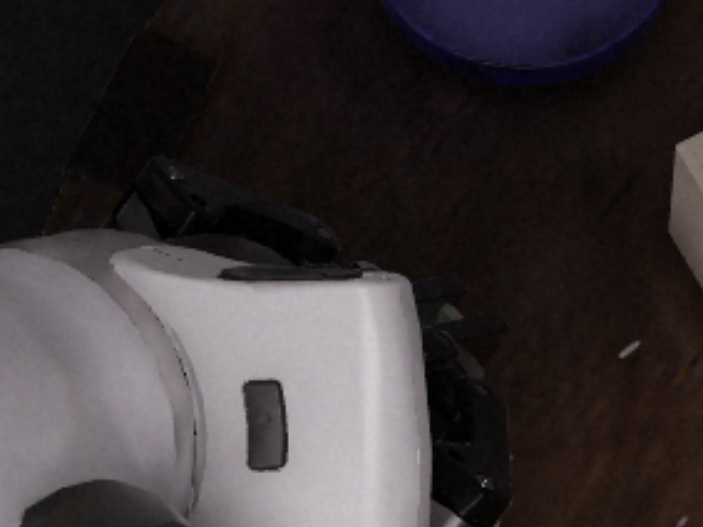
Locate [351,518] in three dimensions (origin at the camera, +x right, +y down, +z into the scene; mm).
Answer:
(0, 58, 1344)

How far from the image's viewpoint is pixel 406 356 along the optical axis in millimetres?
1344

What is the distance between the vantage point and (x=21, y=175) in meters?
2.455

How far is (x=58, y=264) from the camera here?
1346 mm

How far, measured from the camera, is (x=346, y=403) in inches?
52.82

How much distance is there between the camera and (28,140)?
2.461 m

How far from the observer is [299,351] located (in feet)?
4.407

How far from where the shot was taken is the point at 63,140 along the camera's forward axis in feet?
8.073

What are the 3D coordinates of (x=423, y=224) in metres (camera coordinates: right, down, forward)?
(0.021, -0.011, 1.736)

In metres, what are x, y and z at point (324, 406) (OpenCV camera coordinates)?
(-0.006, 0.032, 1.343)

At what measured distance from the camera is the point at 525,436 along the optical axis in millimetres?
1710

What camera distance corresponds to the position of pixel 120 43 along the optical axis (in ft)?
8.127
